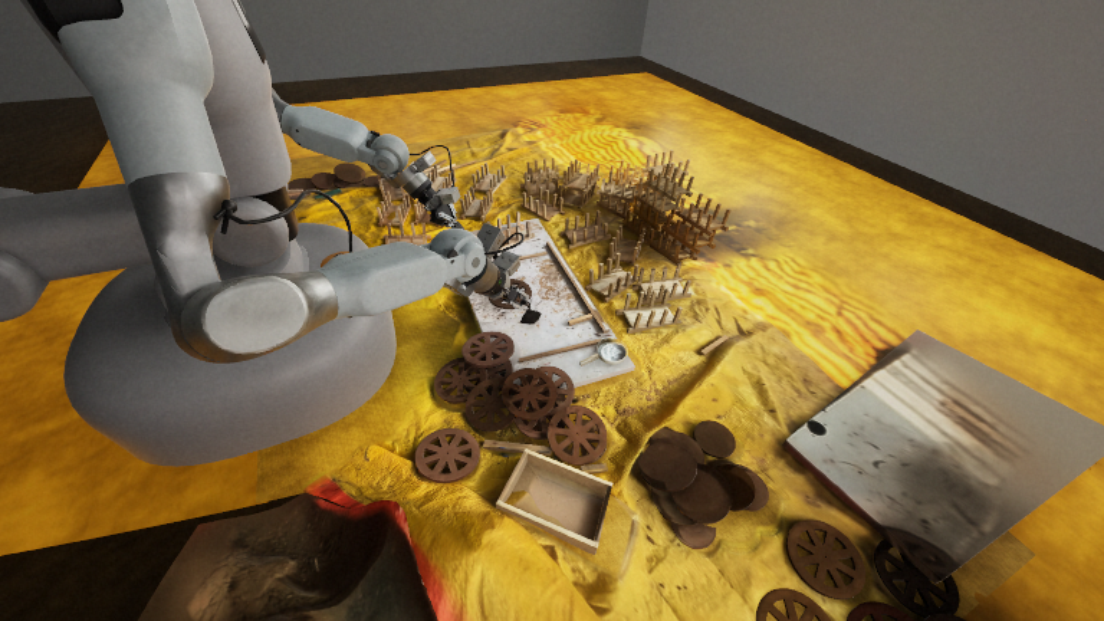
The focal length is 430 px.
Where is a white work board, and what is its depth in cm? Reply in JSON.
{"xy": [548, 292], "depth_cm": 130.2}
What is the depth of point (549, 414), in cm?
97.9
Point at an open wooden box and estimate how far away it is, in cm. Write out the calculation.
Position in the image: (574, 498)
Edge pixels: (511, 475), (603, 519)
Size in pixels = sqrt((603 - 511)**2 + (519 - 475)**2) = 102 px
Real size ~ 19.3 cm
Distance from the camera = focal length * real size / size in pixels = 430 * 19.3 / 102 = 81.4 cm
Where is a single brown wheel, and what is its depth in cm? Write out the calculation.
Position in the image: (444, 454)
Edge pixels: (415, 455), (479, 455)
Size in pixels = 479 - 415 = 64 px
Real size ~ 13.1 cm
Distance from the camera = focal length * real size / size in pixels = 430 * 13.1 / 64 = 88.0 cm
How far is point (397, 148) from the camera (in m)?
1.092
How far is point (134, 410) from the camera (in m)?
0.709
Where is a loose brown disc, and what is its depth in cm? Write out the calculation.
Position in the image: (715, 489)
Edge pixels: (687, 517), (724, 476)
Size in pixels = sqrt((724 - 687)**2 + (517 - 476)**2) = 55 px
Real size ~ 11.6 cm
Distance from the camera = focal length * real size / size in pixels = 430 * 11.6 / 55 = 90.7 cm
